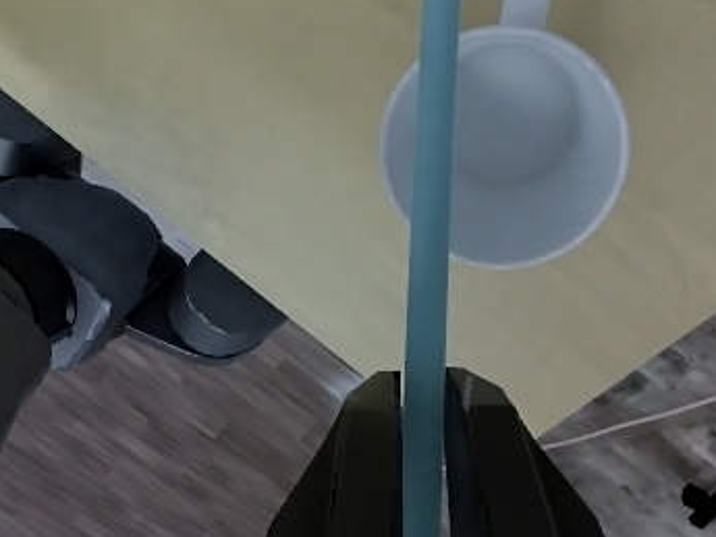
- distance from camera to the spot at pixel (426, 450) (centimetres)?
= 9
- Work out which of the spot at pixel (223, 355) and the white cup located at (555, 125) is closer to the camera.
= white cup located at (555, 125)
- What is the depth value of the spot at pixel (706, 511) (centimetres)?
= 112
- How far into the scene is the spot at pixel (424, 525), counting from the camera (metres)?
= 0.09
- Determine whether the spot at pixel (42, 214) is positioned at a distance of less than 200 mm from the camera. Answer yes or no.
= no
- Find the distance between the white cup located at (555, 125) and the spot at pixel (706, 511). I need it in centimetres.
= 126
